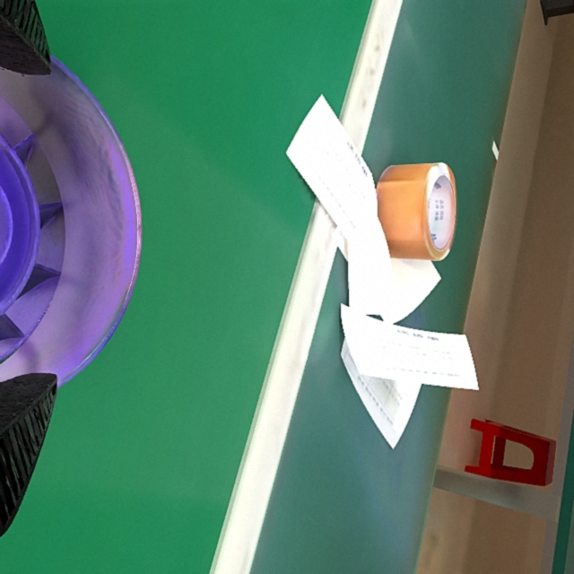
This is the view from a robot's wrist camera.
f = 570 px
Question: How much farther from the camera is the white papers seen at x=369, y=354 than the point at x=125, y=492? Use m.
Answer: 0.185

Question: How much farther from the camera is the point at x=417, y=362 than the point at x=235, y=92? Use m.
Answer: 0.121

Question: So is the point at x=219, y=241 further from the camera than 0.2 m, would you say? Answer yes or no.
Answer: Yes.

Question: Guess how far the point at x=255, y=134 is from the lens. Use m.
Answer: 0.434

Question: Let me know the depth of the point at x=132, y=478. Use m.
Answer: 0.359

